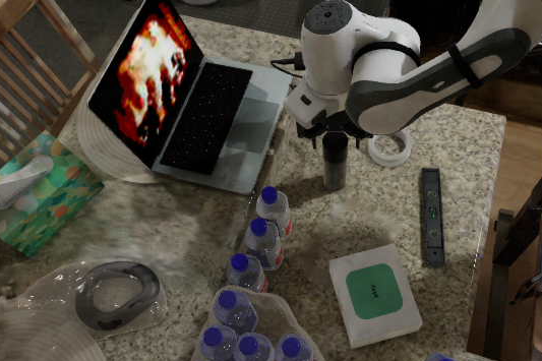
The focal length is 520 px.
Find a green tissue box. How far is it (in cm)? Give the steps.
Location: (50, 199)
Edge pixels: (7, 163), (65, 224)
Span in the image = √((65 − 7)² + (224 − 163)²) = 84 px
Actual span ≈ 15.6 cm
Depth = focal length × actual span ÷ span in the image = 520 × 15.6 ÷ 84 = 96.6 cm
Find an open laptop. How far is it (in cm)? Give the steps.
Location: (143, 93)
Edge pixels: (111, 58), (268, 147)
Span in the image = √((268 − 111)² + (147 − 58)²) = 180 px
Actual span ≈ 34.4 cm
Depth = focal length × actual span ÷ span in the image = 520 × 34.4 ÷ 180 = 99.4 cm
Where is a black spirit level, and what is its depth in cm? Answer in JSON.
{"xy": [433, 183], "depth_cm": 115.7}
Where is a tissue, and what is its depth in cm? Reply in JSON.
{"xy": [8, 186], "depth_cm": 93.6}
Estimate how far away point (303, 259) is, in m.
1.11
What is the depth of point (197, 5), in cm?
265.6
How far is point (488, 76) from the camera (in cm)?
66.4
